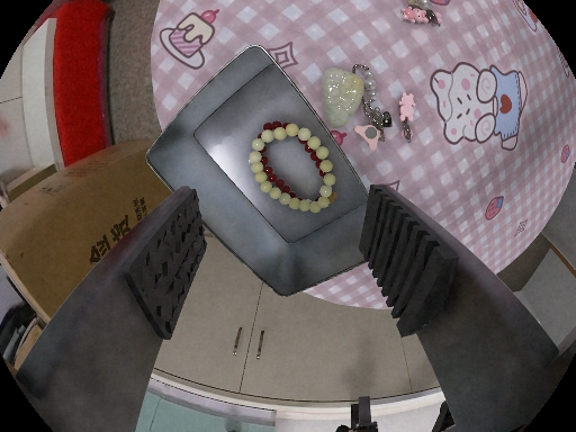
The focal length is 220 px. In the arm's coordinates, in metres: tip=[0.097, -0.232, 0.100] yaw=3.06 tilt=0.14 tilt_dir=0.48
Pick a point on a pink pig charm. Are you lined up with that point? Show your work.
Pink pig charm: pixel (414, 15)
Going straight down, the gripper lands at: (298, 141)
Offset right in the picture ≈ 0.086 m
Offset up in the picture ≈ 0.120 m
Picture right, in the arm's axes = (cos(yaw), sin(yaw)) = (cos(3.06), sin(3.06)) = (-0.997, 0.082)
Picture up, in the arm's axes = (-sin(yaw), cos(yaw)) = (-0.082, -0.997)
Move = offset right × picture right + offset up × picture up = 0.086 × (-0.997, 0.082) + 0.120 × (-0.082, -0.997) = (-0.096, -0.113) m
Goal = tip + move = (0.097, -0.232) + (-0.096, -0.113) = (0.001, -0.345) m
Length of the move = √((-0.096)² + (-0.113)²) = 0.148 m
Lined up (within 0.02 m)? 0.148 ≥ 0.02, so no
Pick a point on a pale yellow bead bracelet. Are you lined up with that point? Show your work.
Pale yellow bead bracelet: pixel (303, 134)
Going straight down, the gripper lands at: (298, 141)
Offset right in the picture ≈ 0.003 m
Offset up in the picture ≈ 0.009 m
Picture right, in the arm's axes = (cos(yaw), sin(yaw)) = (cos(3.06), sin(3.06)) = (-0.997, 0.082)
Picture up, in the arm's axes = (-sin(yaw), cos(yaw)) = (-0.082, -0.997)
Move = offset right × picture right + offset up × picture up = 0.003 × (-0.997, 0.082) + 0.009 × (-0.082, -0.997) = (-0.004, -0.009) m
Goal = tip + move = (0.097, -0.232) + (-0.004, -0.009) = (0.093, -0.241) m
Length of the move = √((-0.004)² + (-0.009)²) = 0.010 m
Lined up (within 0.02 m)? 0.010 < 0.02, so yes
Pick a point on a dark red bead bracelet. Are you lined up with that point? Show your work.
Dark red bead bracelet: pixel (281, 182)
Going straight down, the gripper lands at: (298, 141)
Offset right in the picture ≈ -0.012 m
Offset up in the picture ≈ -0.033 m
Picture right, in the arm's axes = (cos(yaw), sin(yaw)) = (cos(3.06), sin(3.06)) = (-0.997, 0.082)
Picture up, in the arm's axes = (-sin(yaw), cos(yaw)) = (-0.082, -0.997)
Move = offset right × picture right + offset up × picture up = -0.012 × (-0.997, 0.082) + (-0.033) × (-0.082, -0.997) = (0.015, 0.032) m
Goal = tip + move = (0.097, -0.232) + (0.015, 0.032) = (0.112, -0.200) m
Length of the move = √(0.015² + 0.032²) = 0.035 m
Lined up (within 0.02 m)? 0.035 ≥ 0.02, so no
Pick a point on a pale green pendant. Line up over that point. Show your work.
Pale green pendant: pixel (343, 101)
Going straight down, the gripper lands at: (298, 141)
Offset right in the picture ≈ 0.032 m
Offset up in the picture ≈ 0.036 m
Picture right, in the arm's axes = (cos(yaw), sin(yaw)) = (cos(3.06), sin(3.06)) = (-0.997, 0.082)
Picture up, in the arm's axes = (-sin(yaw), cos(yaw)) = (-0.082, -0.997)
Move = offset right × picture right + offset up × picture up = 0.032 × (-0.997, 0.082) + 0.036 × (-0.082, -0.997) = (-0.035, -0.033) m
Goal = tip + move = (0.097, -0.232) + (-0.035, -0.033) = (0.062, -0.265) m
Length of the move = √((-0.035)² + (-0.033)²) = 0.048 m
Already lined up (within 0.02 m)? 0.048 ≥ 0.02, so no
